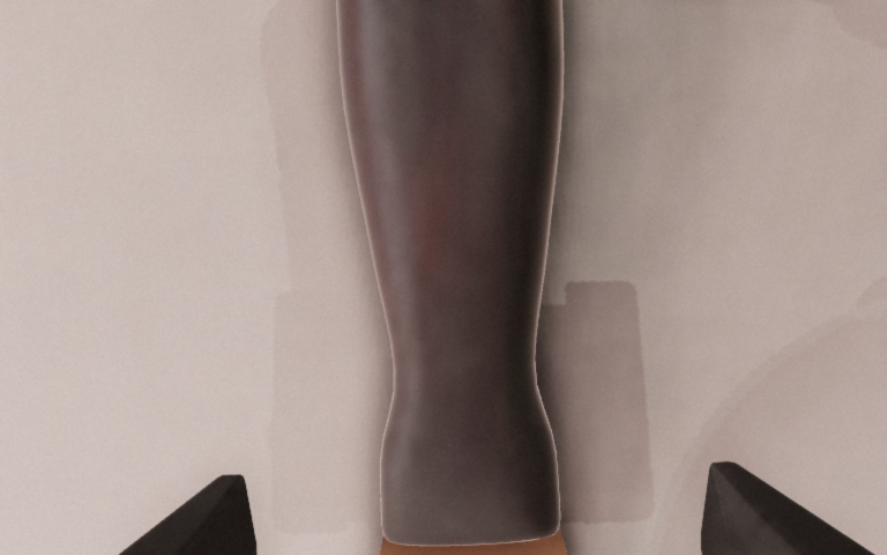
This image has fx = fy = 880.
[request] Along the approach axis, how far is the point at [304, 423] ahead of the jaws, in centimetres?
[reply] 3.2
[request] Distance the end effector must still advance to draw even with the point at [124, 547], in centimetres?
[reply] 2.5
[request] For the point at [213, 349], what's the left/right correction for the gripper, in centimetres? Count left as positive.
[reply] +4.3
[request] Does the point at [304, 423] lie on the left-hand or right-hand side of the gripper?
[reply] left
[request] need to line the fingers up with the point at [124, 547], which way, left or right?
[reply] left
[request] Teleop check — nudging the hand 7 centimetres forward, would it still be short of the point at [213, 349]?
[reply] No.
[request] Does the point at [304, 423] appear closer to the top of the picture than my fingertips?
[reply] Yes.
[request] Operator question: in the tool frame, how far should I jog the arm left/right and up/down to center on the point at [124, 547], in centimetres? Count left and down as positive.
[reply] [+5.9, +3.2]
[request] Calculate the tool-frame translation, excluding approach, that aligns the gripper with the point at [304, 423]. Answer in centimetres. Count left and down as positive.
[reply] [+2.8, +1.1]
